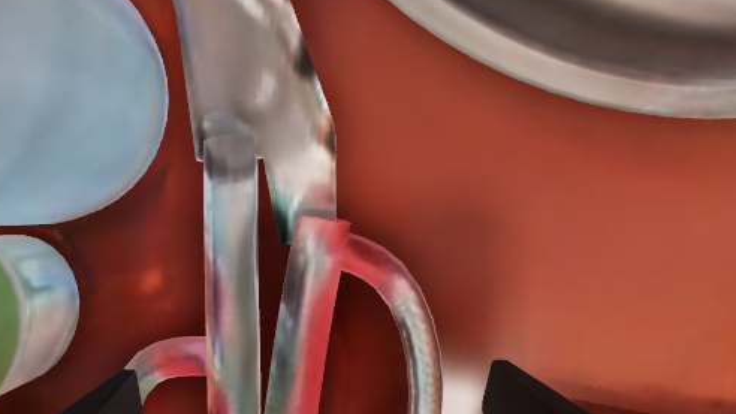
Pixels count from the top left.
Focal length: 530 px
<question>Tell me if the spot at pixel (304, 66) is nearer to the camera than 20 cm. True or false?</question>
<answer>True.</answer>
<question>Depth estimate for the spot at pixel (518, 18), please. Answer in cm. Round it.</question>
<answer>It's 13 cm away.</answer>
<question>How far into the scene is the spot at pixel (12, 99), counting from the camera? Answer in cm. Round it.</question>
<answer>8 cm or so.</answer>
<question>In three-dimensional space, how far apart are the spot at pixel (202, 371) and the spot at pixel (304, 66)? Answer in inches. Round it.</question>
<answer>About 3 in, straight-line.</answer>
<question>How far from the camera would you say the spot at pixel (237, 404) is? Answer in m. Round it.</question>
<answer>The spot at pixel (237, 404) sits about 0.12 m away.</answer>
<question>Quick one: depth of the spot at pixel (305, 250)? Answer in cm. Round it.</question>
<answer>About 12 cm.</answer>
